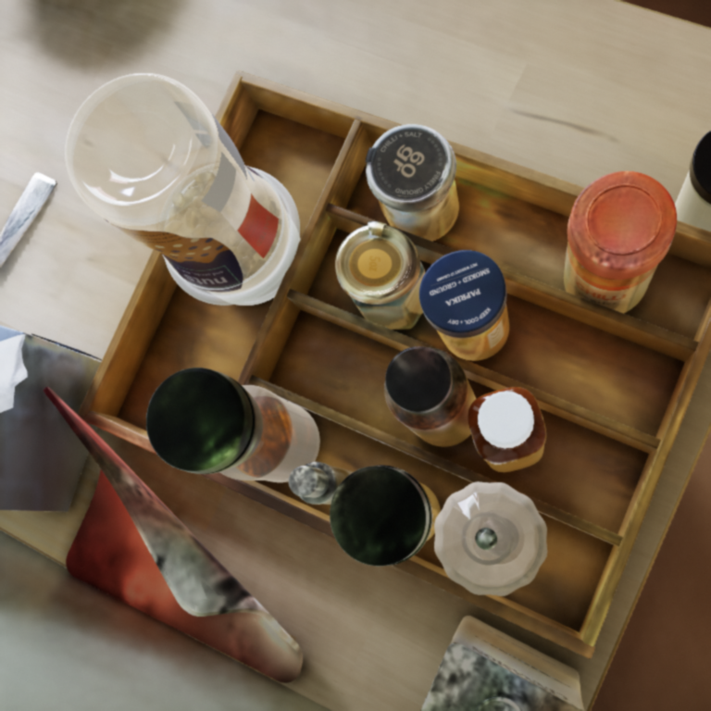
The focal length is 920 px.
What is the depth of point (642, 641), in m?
1.404
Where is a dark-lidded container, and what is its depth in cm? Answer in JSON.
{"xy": [364, 513], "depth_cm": 47.6}
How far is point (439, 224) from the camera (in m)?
0.605
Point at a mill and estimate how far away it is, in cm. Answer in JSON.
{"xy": [508, 537], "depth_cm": 46.5}
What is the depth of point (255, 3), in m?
0.706
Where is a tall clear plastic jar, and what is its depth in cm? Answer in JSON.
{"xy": [168, 189], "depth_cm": 45.4}
